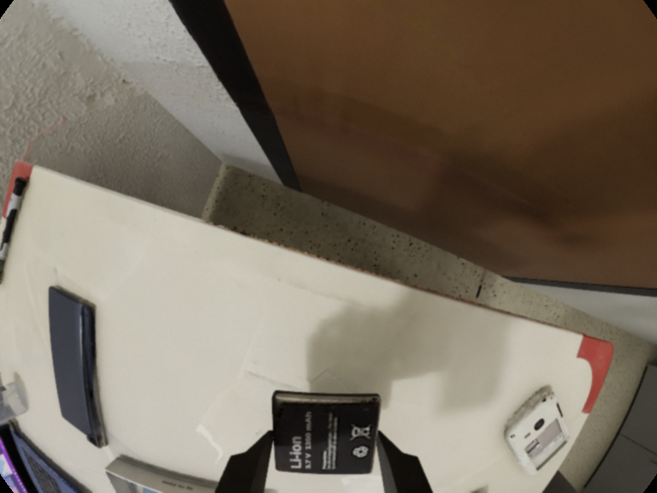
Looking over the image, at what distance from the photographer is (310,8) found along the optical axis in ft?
0.537

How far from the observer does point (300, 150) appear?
52.5 cm

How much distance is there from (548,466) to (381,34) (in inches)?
18.11

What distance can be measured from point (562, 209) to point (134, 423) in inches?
21.75

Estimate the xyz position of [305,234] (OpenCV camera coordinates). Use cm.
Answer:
(-7.8, -4.2, 93.9)

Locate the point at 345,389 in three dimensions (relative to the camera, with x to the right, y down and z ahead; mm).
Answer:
(11, 97, 170)

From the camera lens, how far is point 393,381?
170mm

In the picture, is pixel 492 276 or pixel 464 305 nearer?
pixel 464 305

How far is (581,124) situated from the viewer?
14.5 centimetres

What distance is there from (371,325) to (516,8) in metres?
0.227

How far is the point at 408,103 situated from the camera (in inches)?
9.94

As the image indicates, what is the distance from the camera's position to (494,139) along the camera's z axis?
9.41 inches

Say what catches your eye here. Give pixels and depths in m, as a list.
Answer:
- black phone battery (313, 440): 0.114 m
- white phone (525, 435): 0.152 m

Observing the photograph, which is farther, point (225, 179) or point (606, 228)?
point (225, 179)

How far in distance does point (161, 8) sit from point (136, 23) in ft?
0.240

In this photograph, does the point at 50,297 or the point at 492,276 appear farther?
the point at 492,276

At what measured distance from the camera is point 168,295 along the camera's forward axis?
0.173 meters

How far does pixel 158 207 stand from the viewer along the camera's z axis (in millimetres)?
176
